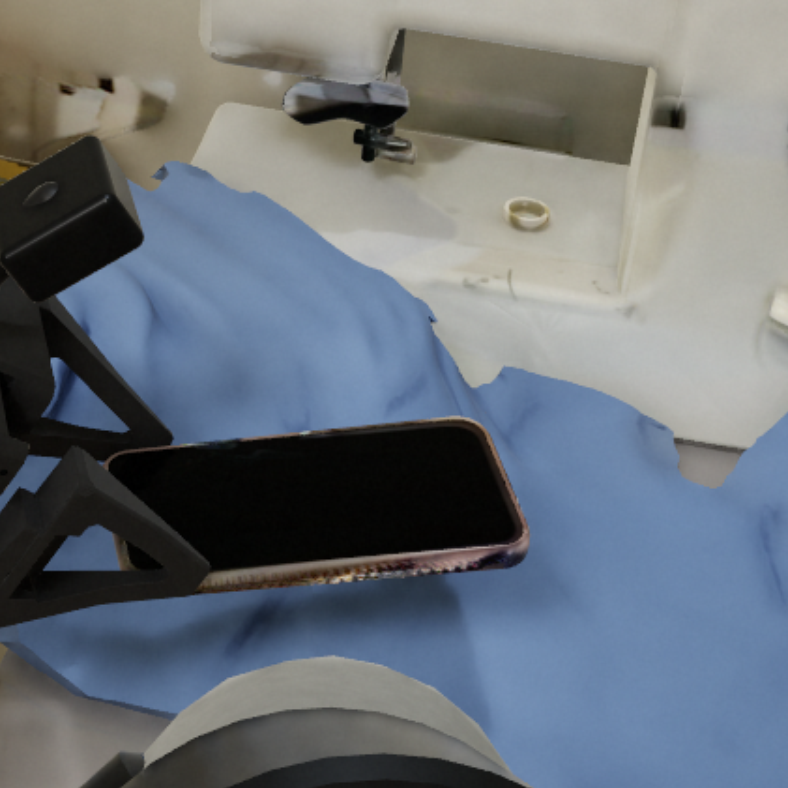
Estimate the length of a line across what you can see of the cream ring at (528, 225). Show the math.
Real span ≈ 2.5 cm
Edge pixels: (503, 214), (550, 214)
Apparent span = 550 - 503 = 47 px
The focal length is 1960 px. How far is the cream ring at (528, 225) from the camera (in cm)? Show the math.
Depth = focal length · real span / apparent span = 1960 · 2.5 / 47 = 104.3 cm
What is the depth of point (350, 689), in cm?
36.4
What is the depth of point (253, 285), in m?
0.882
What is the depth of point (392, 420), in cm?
84.9
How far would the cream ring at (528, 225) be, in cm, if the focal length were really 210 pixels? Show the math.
Depth = focal length · real span / apparent span = 210 · 2.5 / 47 = 11.2 cm
